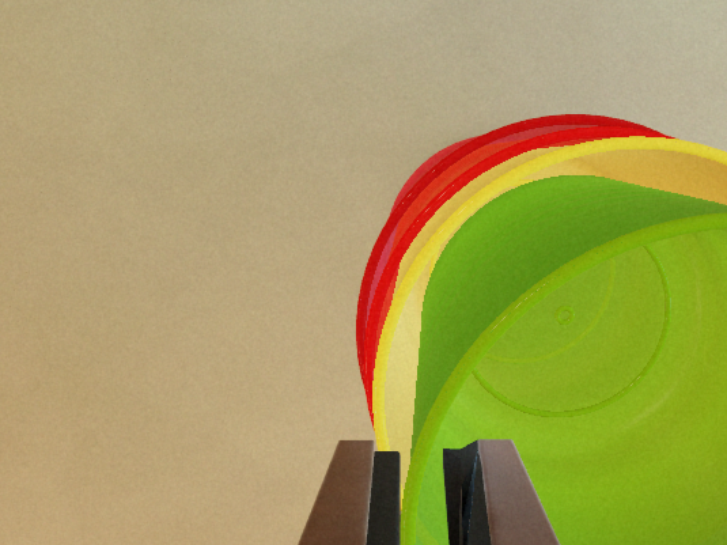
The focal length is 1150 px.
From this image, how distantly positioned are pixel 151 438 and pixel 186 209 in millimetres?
58

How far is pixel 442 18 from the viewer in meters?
0.269

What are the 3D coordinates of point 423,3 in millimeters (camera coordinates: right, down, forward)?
(14, -63, 268)

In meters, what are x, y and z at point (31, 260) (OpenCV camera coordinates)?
(-0.078, -0.003, 0.276)

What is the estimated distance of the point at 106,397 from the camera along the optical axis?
284 mm

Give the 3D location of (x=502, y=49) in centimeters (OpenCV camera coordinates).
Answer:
(3.3, -5.3, 27.1)

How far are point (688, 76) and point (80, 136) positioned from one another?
0.146 m

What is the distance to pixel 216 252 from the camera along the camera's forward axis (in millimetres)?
278

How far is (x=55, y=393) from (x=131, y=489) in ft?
0.100

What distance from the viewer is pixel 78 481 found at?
288 mm

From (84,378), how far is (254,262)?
5.0cm

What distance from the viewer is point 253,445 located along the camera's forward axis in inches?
11.35

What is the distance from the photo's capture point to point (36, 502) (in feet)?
0.946

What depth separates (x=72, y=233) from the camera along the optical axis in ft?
0.901

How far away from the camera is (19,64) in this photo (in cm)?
26.6

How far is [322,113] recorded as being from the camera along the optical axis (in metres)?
0.272
